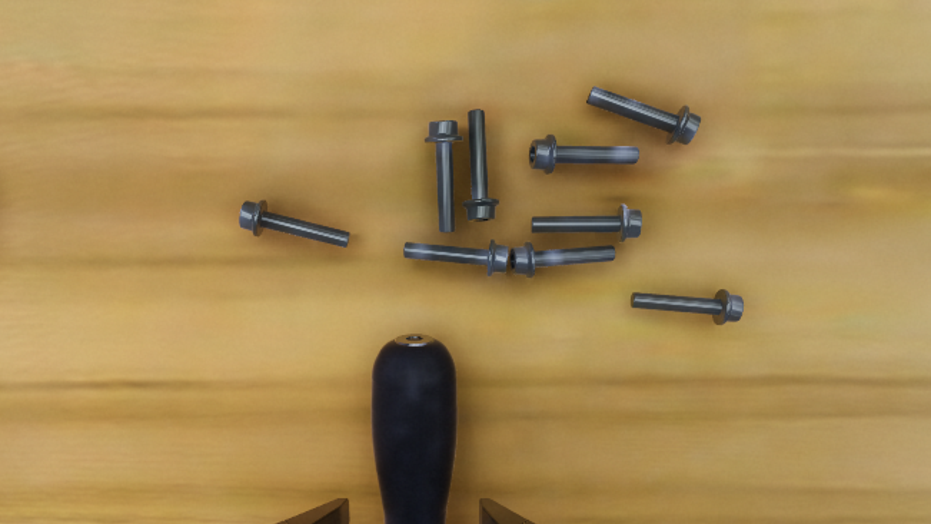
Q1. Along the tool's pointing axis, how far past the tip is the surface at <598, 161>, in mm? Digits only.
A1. 7

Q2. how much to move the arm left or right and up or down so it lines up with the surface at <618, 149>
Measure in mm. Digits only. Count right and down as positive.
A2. 70, -128

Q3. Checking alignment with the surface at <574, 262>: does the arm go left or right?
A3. right

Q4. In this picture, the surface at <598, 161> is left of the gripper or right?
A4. right

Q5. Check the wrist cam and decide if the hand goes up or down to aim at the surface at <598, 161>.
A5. up

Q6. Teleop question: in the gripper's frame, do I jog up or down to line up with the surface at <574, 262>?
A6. up

